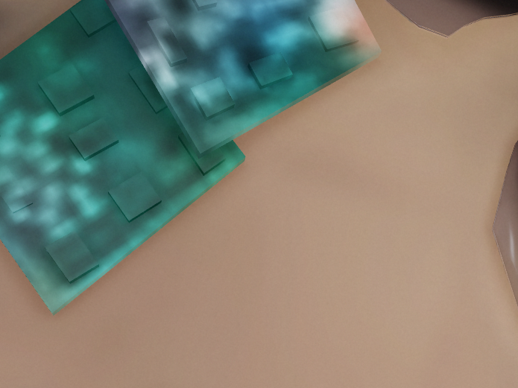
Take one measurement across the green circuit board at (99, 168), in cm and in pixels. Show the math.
Real span ~ 3.9 cm
Edge pixels: (12, 50), (150, 237)
Span in pixels = sqrt((150 - 12)**2 + (237 - 50)**2) = 232 px
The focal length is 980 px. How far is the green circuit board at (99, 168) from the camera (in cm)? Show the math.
Distance = focal length * real span / span in pixels = 980 * 3.9 / 232 = 16.5 cm
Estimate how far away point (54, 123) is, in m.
0.165
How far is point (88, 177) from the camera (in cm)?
16.5
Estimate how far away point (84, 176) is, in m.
0.165
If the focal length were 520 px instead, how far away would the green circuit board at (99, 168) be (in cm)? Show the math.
Distance = focal length * real span / span in pixels = 520 * 3.9 / 232 = 8.7 cm
